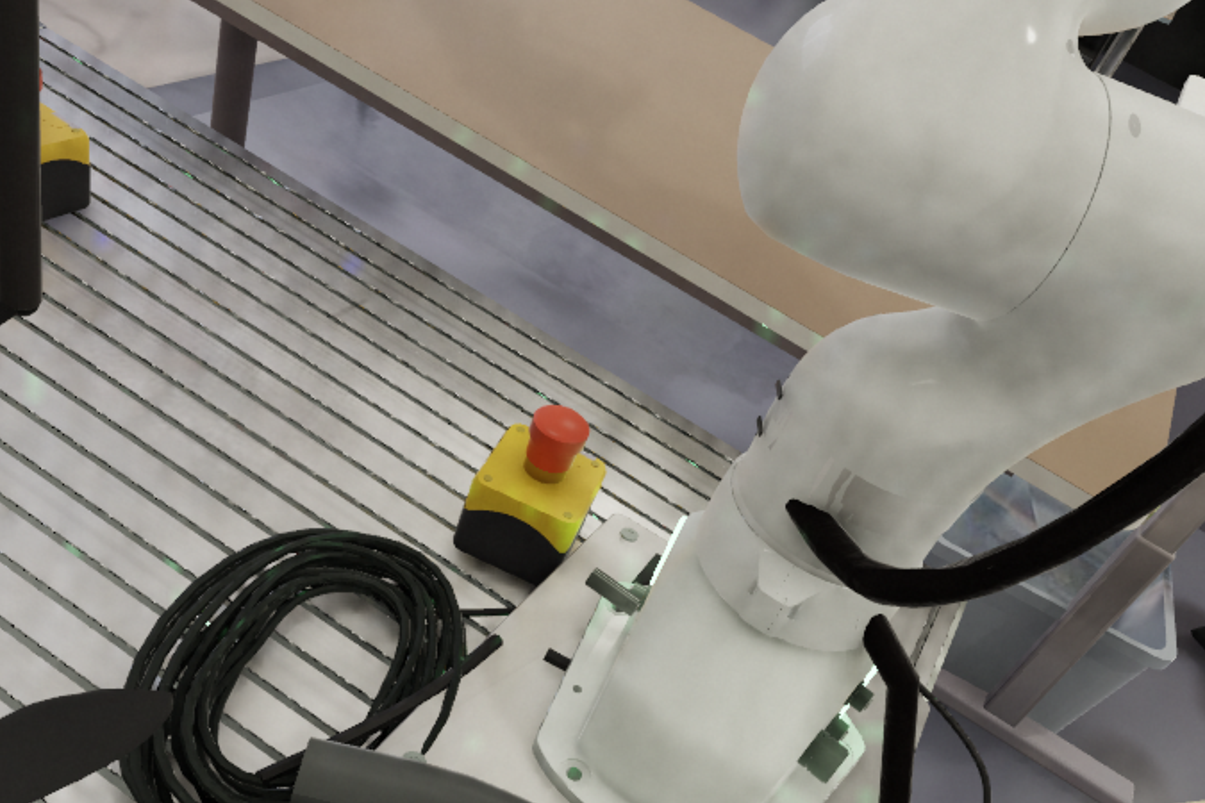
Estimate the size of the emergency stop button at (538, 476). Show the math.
True size ≈ 11.5 cm
Endpoints: (497, 567), (571, 408)
Size in pixels = √((571 - 497)² + (567 - 408)²) = 175 px
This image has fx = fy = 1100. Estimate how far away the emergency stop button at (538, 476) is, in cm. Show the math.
Depth = focal length · true size / size in pixels = 1100 · 11.5 / 175 = 72.3 cm
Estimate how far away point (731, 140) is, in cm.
106.2
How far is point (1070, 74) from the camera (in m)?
0.426
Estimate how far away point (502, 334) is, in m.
0.926
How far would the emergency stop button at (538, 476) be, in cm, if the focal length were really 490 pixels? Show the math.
Depth = focal length · true size / size in pixels = 490 · 11.5 / 175 = 32.2 cm
